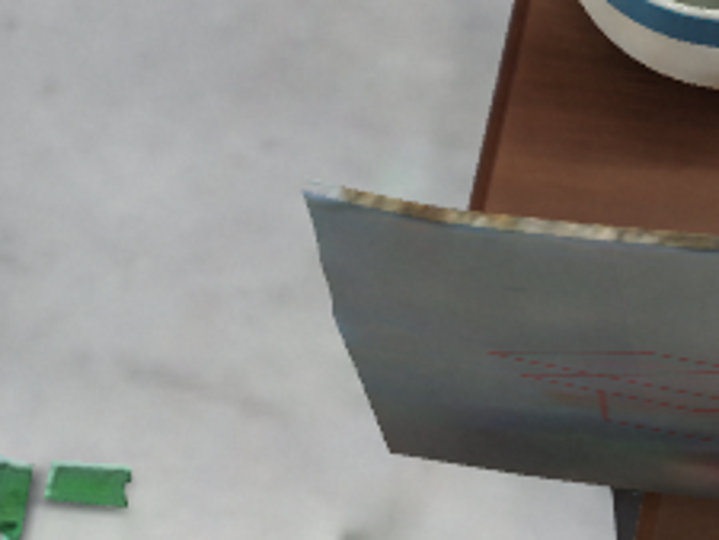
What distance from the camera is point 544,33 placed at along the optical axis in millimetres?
1380

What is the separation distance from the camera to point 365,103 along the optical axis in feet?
7.359

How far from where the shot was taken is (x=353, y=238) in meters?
1.208

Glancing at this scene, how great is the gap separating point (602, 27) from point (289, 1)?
0.921 m

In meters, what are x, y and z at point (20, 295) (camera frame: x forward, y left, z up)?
(2.210, 0.176, -0.013)

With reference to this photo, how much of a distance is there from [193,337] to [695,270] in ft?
3.374

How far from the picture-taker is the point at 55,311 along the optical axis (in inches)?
86.77

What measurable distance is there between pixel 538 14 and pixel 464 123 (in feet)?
2.788

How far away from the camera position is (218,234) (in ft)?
7.270

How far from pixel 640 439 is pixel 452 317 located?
13.1 centimetres

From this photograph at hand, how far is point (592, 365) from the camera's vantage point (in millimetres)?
1287

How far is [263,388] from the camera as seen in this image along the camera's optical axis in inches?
85.60

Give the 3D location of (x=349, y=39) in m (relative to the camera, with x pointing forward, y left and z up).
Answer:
(2.261, 0.005, 0.123)

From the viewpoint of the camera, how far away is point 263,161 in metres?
2.233

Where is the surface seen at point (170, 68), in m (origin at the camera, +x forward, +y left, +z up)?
(2.263, 0.100, 0.107)

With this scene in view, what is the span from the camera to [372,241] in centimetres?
120.6
